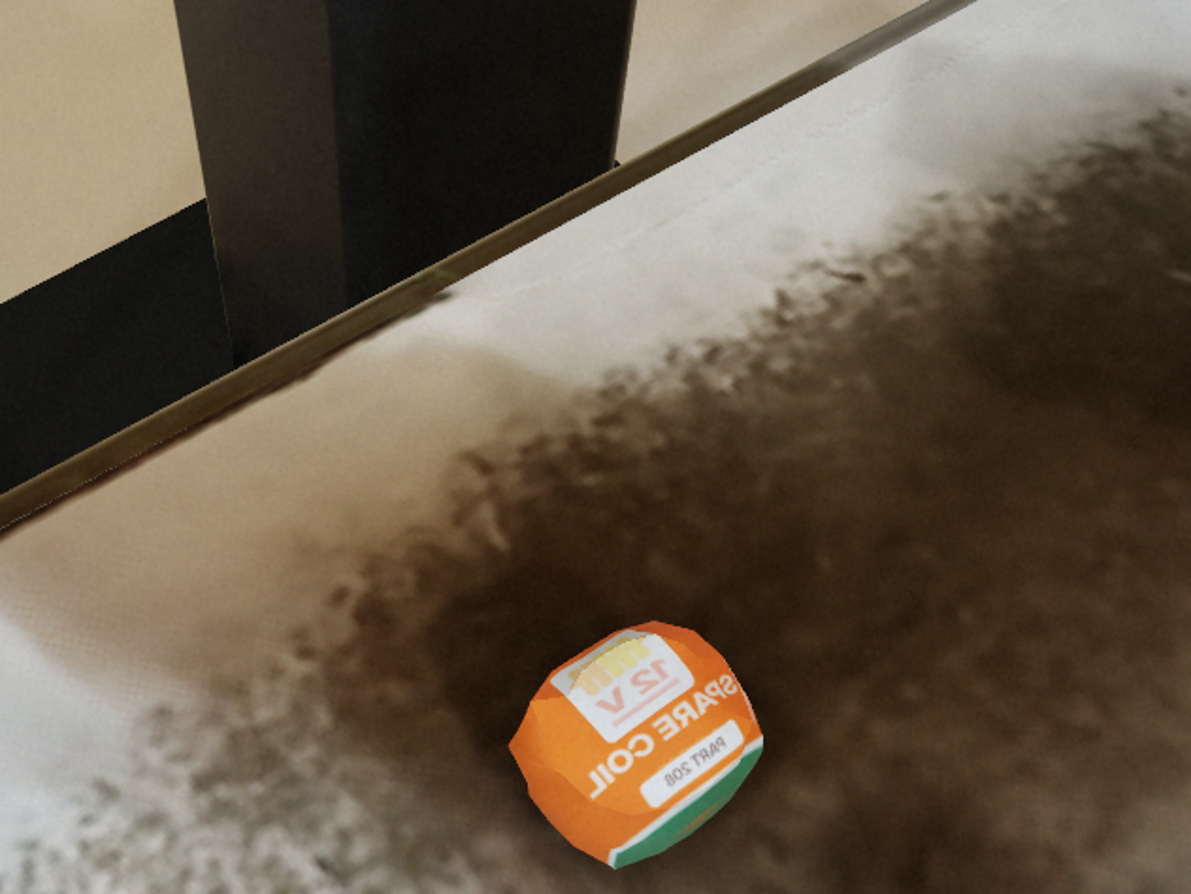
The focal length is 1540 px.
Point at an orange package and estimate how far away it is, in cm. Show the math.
Location: (647, 698)
Opposite edges: (537, 806), (736, 679)
Apparent size = √((736 − 537)² + (806 − 679)²) = 236 px
Actual size ≈ 3.6 cm
Distance = focal length × actual size / apparent size = 1540 × 3.6 / 236 = 23.5 cm
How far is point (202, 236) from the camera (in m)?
1.023
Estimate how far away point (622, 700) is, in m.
0.227
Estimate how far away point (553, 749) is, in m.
0.228
